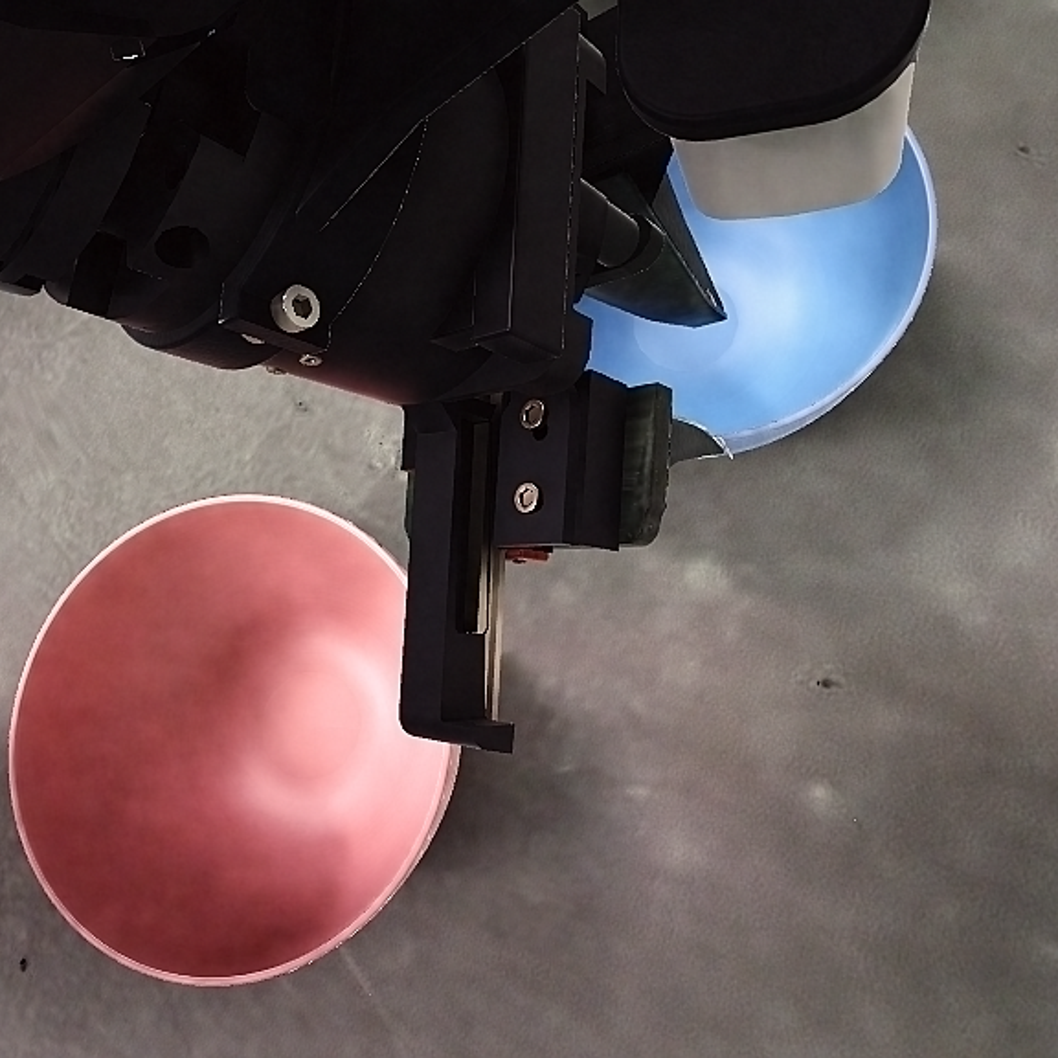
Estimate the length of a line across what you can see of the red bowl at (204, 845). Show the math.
True size ~ 14.9 cm
Edge pixels: (156, 516), (294, 969)
Size in pixels = sqrt((294 - 156)**2 + (969 - 516)**2) = 474 px
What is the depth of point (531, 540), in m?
0.136
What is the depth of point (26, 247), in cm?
8.9
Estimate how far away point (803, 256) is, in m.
0.319
